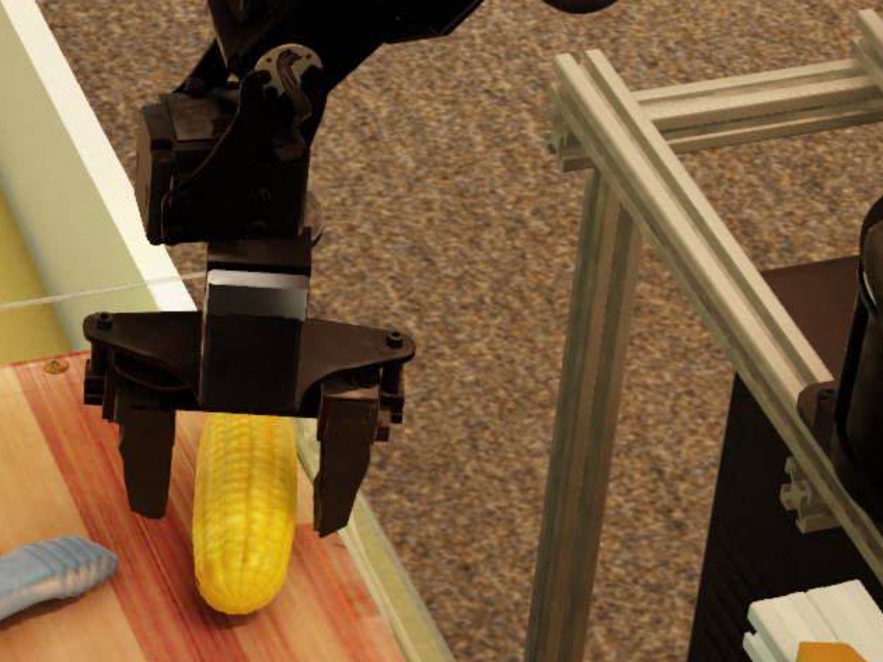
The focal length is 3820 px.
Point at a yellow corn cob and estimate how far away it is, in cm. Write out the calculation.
Pixel: (243, 495)
Endpoints: (193, 511), (295, 517)
Apparent span = √((295 - 193)² + (517 - 511)²) = 102 px
True span ≈ 3.2 cm
Depth = focal length × true span / apparent span = 3820 × 3.2 / 102 = 119.8 cm
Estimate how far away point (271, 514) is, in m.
1.172
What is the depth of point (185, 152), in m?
1.079
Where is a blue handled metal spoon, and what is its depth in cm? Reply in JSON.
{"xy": [63, 570], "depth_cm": 116.5}
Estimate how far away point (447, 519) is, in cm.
202.7
